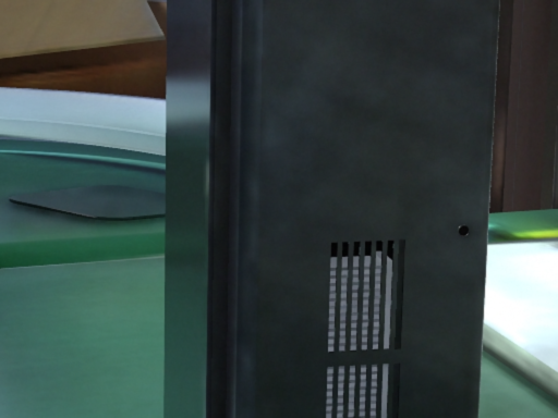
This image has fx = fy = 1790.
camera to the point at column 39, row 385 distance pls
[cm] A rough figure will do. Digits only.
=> 119
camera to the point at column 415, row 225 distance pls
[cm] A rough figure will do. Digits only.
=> 90
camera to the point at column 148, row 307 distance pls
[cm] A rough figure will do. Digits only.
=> 137
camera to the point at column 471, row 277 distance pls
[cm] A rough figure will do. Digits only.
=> 92
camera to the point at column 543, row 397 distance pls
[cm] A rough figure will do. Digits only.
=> 119
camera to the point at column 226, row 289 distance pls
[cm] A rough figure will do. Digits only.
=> 92
